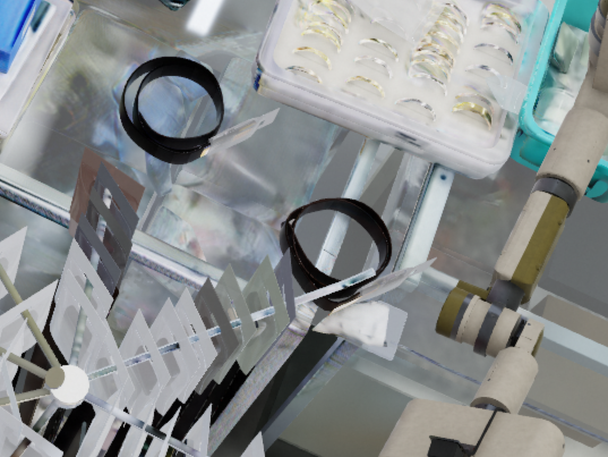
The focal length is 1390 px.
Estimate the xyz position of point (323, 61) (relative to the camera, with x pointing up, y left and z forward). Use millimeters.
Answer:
(250, -29, 2093)

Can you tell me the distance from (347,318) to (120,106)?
445 millimetres

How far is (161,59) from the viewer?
2.032m

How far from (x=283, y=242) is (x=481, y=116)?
0.370 m

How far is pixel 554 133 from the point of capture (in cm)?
213.8

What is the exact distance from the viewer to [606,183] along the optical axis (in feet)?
6.958

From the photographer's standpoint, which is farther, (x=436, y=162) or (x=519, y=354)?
(x=436, y=162)

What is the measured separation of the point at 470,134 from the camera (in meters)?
2.109

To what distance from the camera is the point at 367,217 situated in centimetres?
201.7

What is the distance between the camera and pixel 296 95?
205.0 centimetres

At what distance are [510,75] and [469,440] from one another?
1.017 meters

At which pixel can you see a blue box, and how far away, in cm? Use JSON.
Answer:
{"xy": [3, 16], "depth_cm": 184.6}

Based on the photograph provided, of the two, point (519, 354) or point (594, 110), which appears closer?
point (519, 354)

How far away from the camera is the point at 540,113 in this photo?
215.0cm

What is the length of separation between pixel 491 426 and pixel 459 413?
36mm

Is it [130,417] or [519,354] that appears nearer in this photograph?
[130,417]

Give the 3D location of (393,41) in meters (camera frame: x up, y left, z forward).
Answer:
(0.287, -0.137, 2.144)

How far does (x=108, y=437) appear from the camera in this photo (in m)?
1.198

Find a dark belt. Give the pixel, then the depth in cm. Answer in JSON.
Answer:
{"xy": [367, 290], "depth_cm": 195.1}
